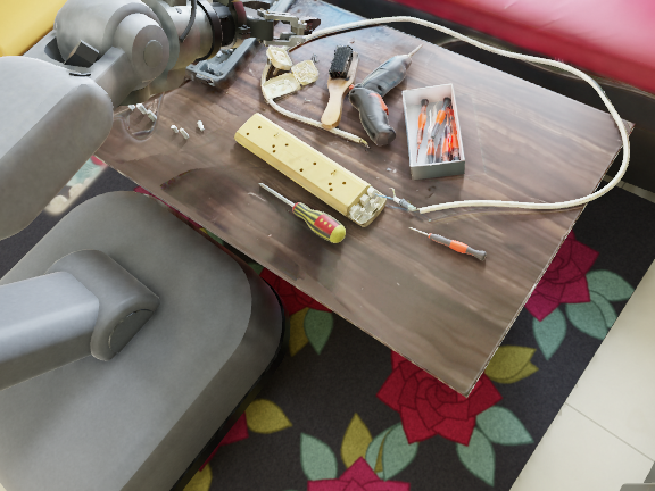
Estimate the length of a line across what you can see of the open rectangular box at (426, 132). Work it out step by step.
Actual span ~ 9.3 cm
Edge pixels: (407, 135), (460, 128)
Span in pixels = sqrt((460 - 407)**2 + (135 - 128)**2) = 53 px
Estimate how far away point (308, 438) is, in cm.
113.0
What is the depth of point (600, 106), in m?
1.102
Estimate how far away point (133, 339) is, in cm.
99.4
